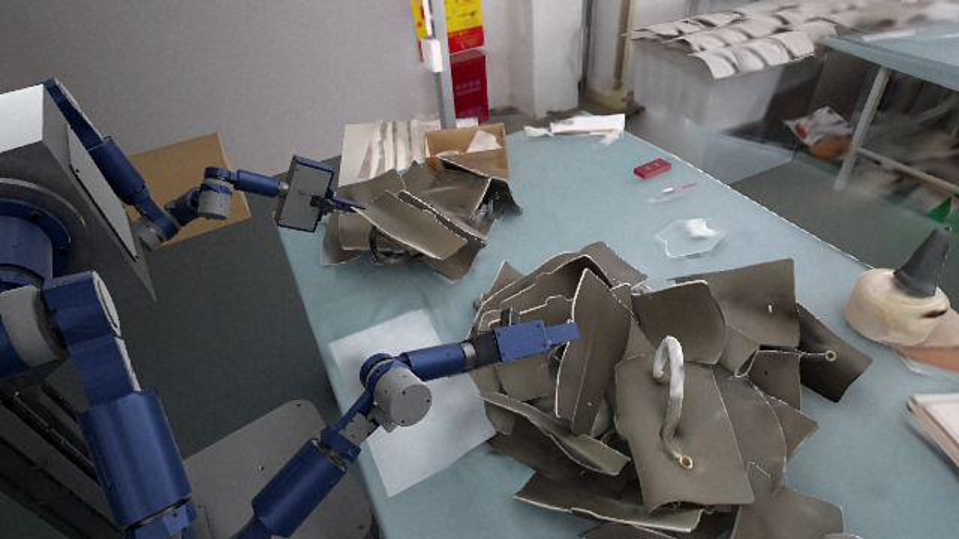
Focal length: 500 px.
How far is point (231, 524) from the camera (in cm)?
126.3
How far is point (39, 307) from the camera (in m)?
0.46
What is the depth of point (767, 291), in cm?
90.4
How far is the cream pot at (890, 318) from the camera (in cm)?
95.0
